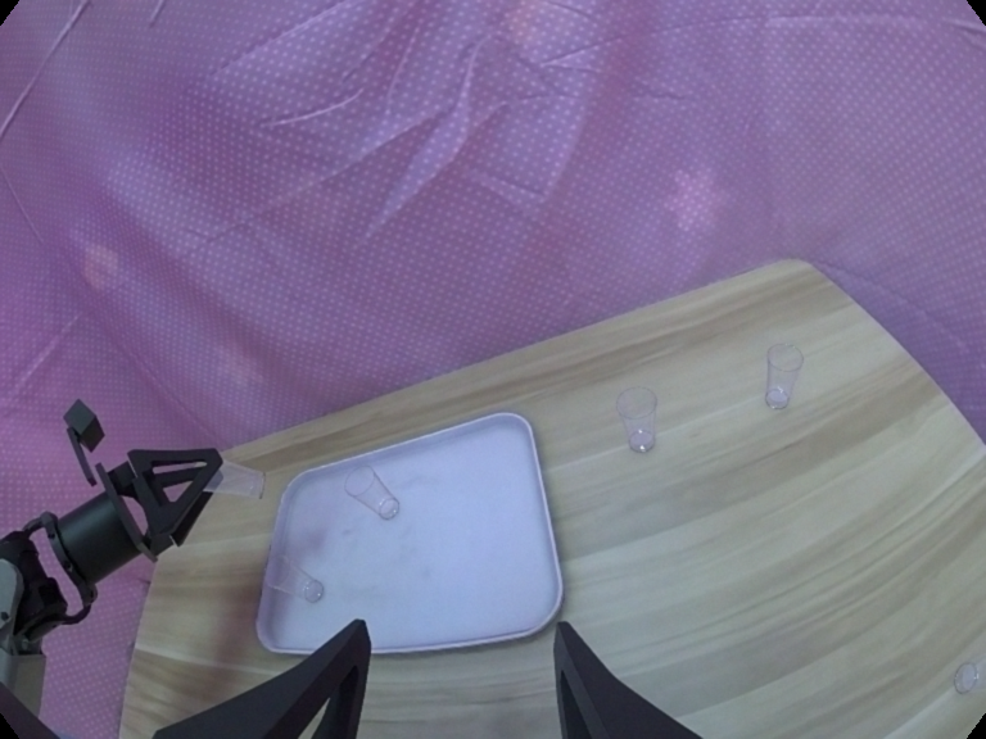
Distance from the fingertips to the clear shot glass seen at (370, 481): 29 cm.
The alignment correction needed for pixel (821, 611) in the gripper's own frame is 23 cm right and 10 cm down.
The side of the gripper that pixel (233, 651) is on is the left.
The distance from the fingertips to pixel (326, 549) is 33 cm.
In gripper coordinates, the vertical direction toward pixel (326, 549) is down.
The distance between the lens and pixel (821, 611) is 18 cm.
